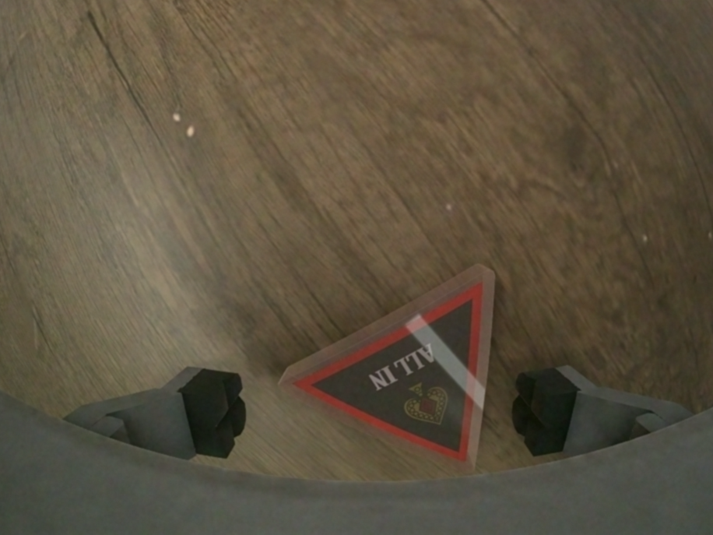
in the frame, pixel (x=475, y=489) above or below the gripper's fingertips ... Below.
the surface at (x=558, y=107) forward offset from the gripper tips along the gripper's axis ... 0.6 in.
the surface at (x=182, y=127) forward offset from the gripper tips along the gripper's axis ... 0.6 in.
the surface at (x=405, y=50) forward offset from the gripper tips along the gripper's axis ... 0.6 in.
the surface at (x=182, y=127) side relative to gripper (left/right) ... Left.
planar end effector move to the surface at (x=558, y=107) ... Right by 2.2 in, up by 3.2 in.
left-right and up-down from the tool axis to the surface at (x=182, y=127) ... Left by 2.4 in, up by 3.0 in.
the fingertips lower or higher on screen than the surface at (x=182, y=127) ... Lower.
